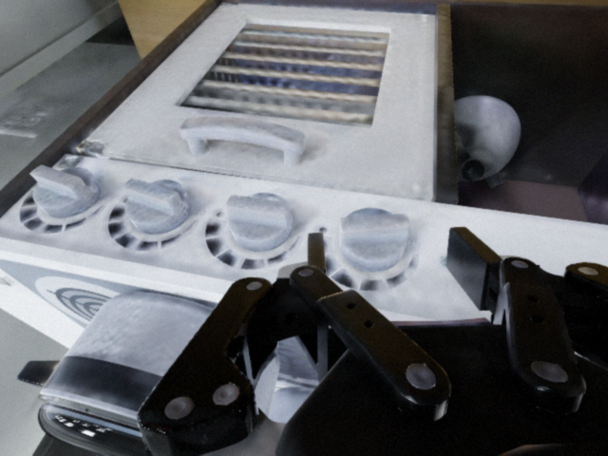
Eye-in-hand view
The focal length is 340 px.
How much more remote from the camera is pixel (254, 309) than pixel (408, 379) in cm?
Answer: Pixel (254, 309) is more remote from the camera than pixel (408, 379) by 3.6 cm.
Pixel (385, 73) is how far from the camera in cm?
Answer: Pixel (385, 73) lies at roughly 34.8 cm from the camera.
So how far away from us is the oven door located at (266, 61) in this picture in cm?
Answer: In camera coordinates, the oven door located at (266, 61) has a depth of 38.5 cm.
